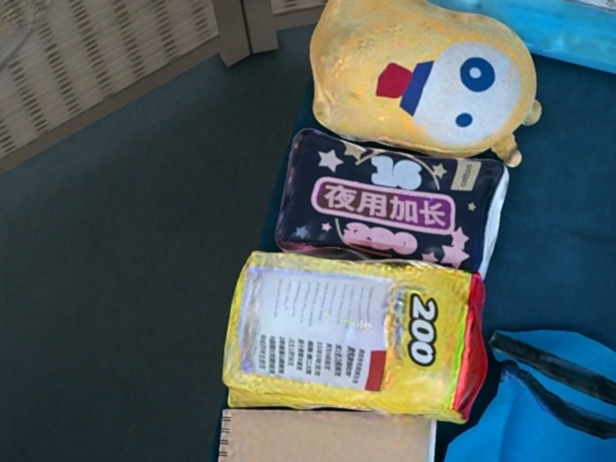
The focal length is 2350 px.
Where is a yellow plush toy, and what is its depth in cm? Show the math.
Pixel: (411, 83)
Edge pixels: (309, 54), (536, 99)
Size in the image = sqrt((536 - 309)**2 + (99 - 54)**2) = 231 px
Actual size ~ 16.6 cm
Depth = focal length * actual size / size in the image = 2350 * 16.6 / 231 = 168.9 cm
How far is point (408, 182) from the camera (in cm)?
165.9
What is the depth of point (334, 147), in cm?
166.8
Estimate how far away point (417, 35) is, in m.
1.641
